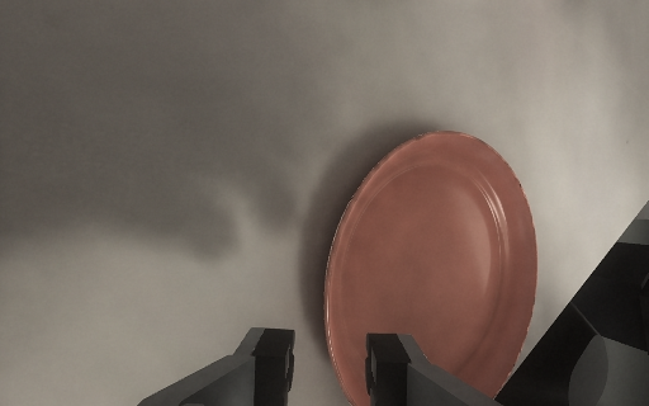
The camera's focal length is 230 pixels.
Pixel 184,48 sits 109 mm from the camera.
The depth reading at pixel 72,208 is 93 mm.
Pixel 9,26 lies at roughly 86 mm from the camera.
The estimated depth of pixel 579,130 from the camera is 284 mm.
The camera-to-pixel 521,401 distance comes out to 322 mm.
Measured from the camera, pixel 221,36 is 116 mm away.
